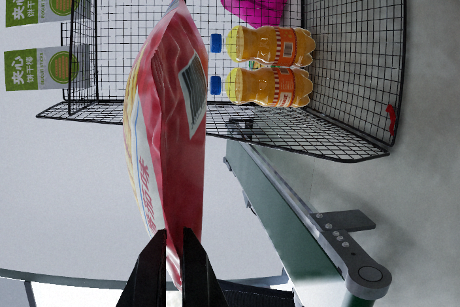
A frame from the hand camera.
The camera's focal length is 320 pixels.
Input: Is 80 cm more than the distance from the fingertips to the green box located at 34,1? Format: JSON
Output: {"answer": true}
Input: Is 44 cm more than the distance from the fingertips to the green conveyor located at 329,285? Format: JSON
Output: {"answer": true}
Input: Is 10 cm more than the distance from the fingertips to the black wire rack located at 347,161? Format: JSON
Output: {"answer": false}
